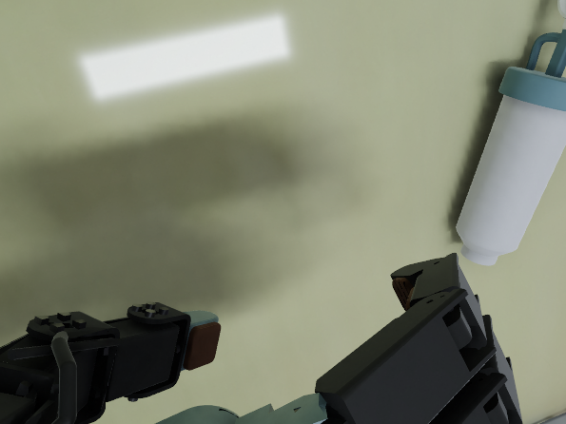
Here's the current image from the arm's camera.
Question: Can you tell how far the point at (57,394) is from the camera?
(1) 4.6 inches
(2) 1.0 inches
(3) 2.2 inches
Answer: 1

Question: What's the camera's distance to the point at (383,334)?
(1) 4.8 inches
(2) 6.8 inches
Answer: 1

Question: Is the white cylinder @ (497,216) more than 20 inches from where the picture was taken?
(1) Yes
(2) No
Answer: 2

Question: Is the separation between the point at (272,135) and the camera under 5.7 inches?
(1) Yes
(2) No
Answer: 2

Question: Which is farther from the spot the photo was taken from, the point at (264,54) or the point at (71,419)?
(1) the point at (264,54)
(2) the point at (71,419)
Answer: 1

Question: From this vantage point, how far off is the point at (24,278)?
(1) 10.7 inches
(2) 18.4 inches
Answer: 1

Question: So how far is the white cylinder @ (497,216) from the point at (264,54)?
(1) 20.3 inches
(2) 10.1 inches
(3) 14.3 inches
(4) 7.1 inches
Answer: 4

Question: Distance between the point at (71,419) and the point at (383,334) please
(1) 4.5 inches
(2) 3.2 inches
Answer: 2

